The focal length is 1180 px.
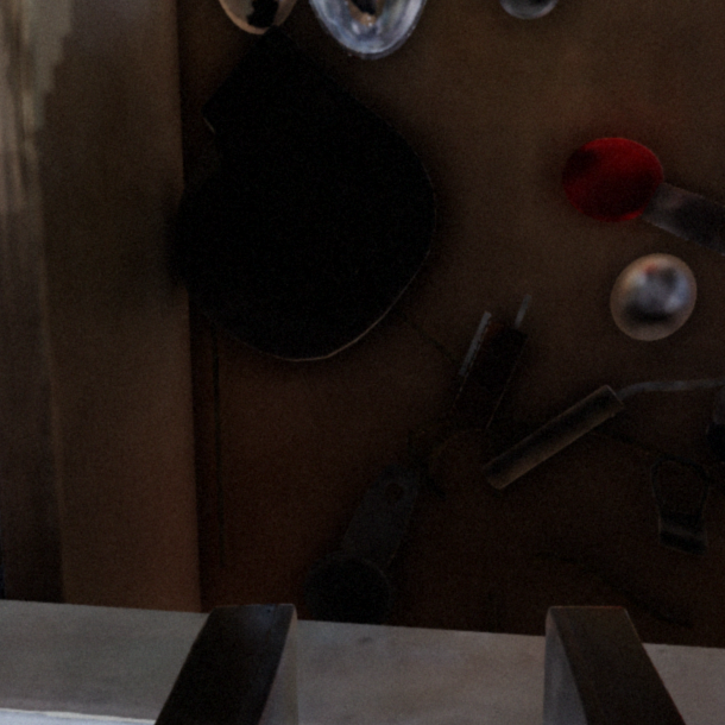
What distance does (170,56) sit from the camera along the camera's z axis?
0.972ft

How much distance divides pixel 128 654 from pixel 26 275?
7.9 cm

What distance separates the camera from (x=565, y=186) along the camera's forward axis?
0.286 metres

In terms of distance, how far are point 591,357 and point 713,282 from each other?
36mm

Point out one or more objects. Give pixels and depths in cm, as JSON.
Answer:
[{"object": "small red measuring spoon", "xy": [625, 178], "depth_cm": 28.7}]

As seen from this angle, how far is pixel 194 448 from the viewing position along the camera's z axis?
12.79 inches

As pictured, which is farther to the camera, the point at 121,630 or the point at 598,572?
the point at 598,572

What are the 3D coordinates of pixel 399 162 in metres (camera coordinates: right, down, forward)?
(0.009, -0.048, 0.284)

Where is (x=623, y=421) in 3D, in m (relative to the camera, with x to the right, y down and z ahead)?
(0.067, 0.015, 0.302)

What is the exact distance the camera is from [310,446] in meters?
0.319

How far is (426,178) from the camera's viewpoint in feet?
0.933

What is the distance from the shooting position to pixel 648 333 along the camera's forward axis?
0.948 feet

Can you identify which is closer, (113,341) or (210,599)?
(113,341)

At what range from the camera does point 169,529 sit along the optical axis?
1.004ft

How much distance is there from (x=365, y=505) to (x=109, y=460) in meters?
0.077

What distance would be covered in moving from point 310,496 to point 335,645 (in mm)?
135

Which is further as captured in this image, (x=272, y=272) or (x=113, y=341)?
(x=272, y=272)

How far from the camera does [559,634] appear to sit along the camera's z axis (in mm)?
94
